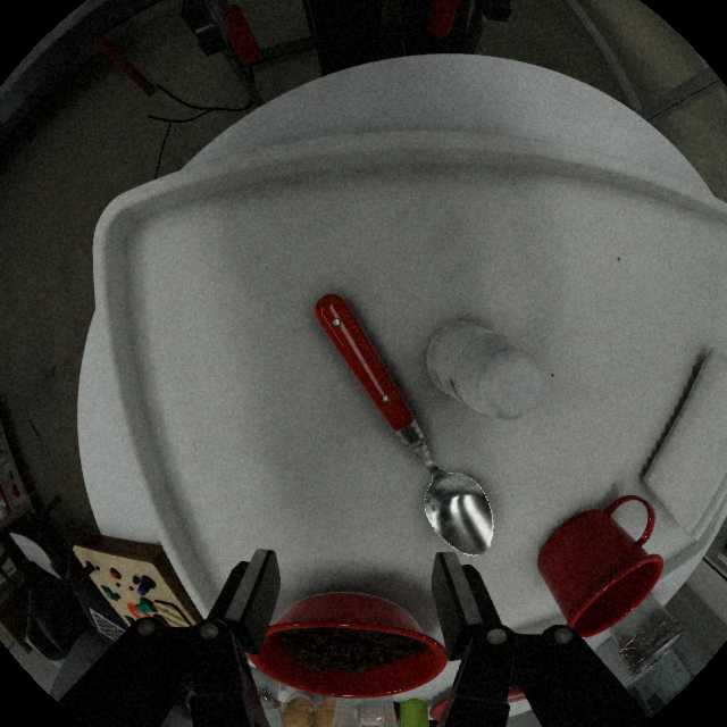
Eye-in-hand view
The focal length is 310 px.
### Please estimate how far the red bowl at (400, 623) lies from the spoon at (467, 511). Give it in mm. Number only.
97

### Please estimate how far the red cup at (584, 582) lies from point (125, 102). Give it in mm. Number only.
1884

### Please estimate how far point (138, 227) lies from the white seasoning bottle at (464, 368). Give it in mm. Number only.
226

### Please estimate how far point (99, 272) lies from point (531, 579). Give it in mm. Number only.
421

